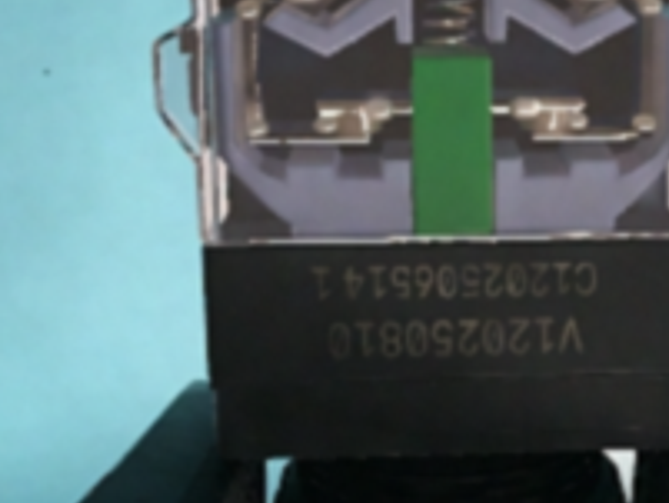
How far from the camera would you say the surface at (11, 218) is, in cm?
~18.5 centimeters
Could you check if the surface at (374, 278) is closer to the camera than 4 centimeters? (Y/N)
N
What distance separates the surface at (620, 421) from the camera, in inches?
~3.9 inches
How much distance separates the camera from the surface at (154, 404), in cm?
~19.3 centimeters
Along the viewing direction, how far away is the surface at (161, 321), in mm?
~188 millimeters
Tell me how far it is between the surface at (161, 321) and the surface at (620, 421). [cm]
~9.8 centimeters
